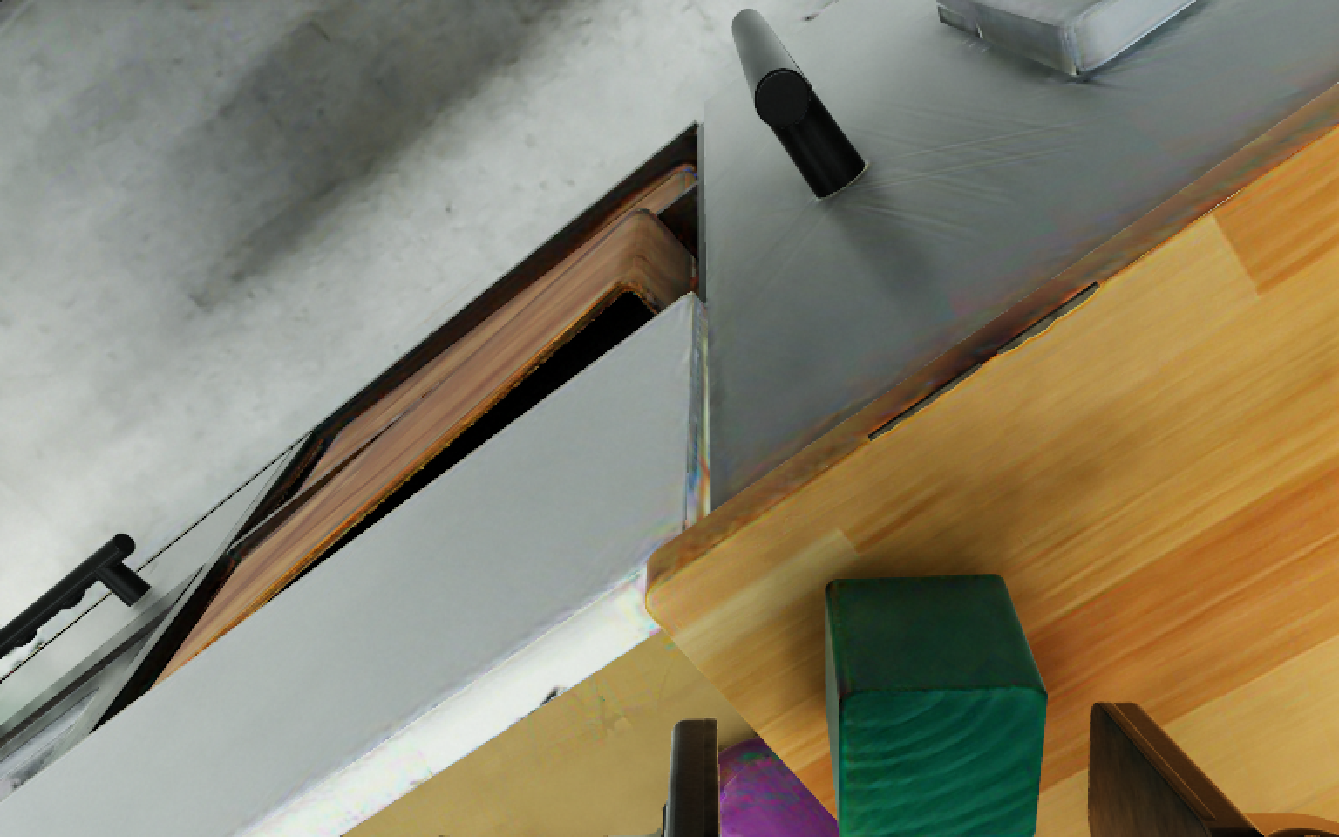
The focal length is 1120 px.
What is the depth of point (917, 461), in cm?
17.4
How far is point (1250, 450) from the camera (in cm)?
17.2
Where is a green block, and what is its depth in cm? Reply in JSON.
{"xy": [931, 726], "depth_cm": 15.8}
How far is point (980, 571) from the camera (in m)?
0.18
